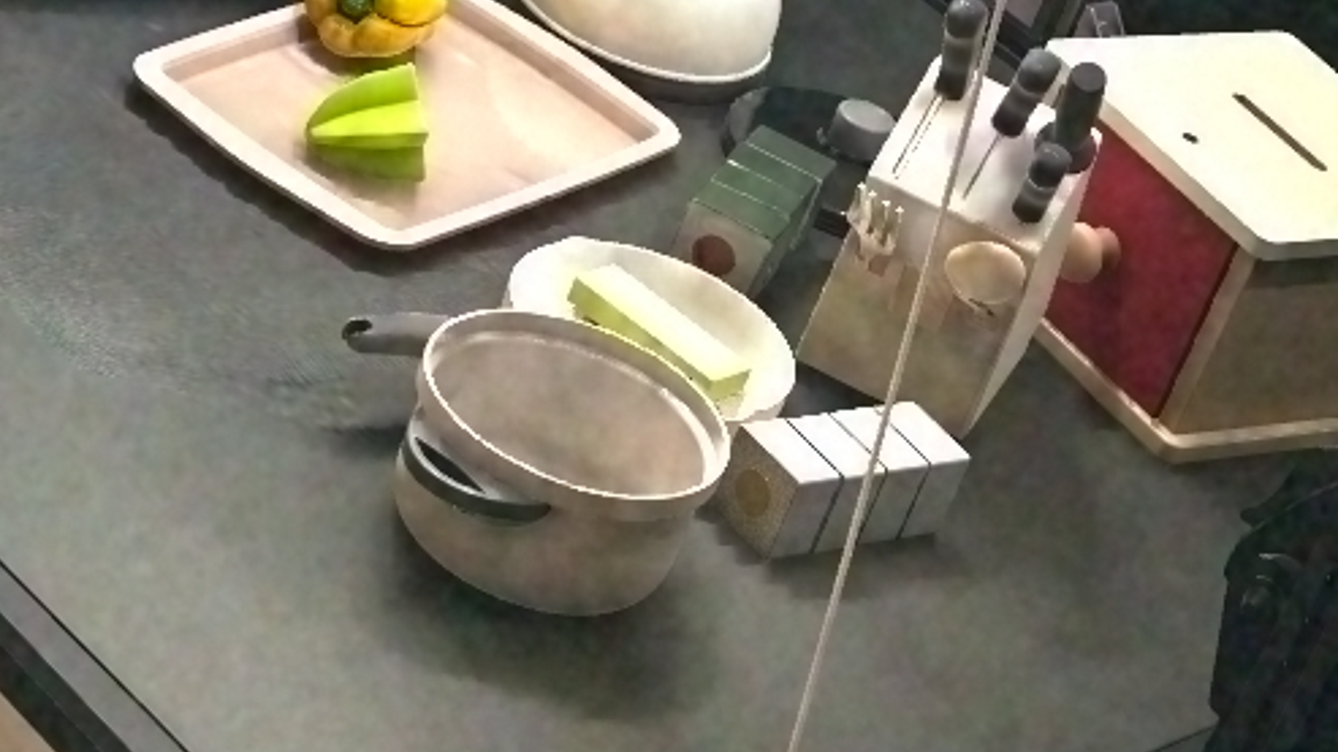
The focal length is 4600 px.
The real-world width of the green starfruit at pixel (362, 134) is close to 0.05 metres.
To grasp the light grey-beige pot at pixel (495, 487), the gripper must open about 0.11 metres.
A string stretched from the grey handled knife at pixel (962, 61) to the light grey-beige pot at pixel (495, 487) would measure 0.29 metres.
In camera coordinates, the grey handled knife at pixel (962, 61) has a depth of 1.76 metres.
